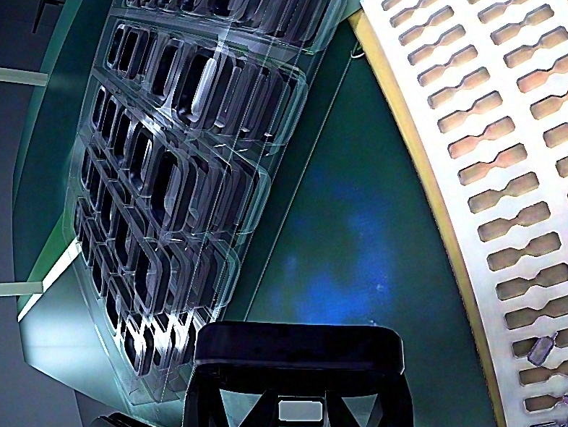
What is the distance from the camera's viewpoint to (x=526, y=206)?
5.89 inches

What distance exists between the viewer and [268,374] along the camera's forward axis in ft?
0.36

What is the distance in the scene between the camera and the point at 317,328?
0.08 meters

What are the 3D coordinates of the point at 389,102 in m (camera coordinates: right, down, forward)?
(0.060, -0.064, 0.208)

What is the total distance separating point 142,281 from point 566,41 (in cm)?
32.5

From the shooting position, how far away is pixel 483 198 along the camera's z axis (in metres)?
0.17

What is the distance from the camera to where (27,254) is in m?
1.56

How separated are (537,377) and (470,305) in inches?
1.98

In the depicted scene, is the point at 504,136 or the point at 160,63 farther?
the point at 160,63

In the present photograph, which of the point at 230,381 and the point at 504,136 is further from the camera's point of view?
the point at 504,136

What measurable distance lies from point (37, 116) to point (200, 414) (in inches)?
73.10

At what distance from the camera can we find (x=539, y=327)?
0.464 feet

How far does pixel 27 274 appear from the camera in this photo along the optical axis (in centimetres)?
159.1

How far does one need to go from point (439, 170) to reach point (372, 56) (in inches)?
3.36

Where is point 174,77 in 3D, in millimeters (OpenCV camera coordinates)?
(-78, -96, 252)

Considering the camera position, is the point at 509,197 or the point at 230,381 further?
the point at 509,197

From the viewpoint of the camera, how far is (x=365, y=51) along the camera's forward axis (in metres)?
0.22
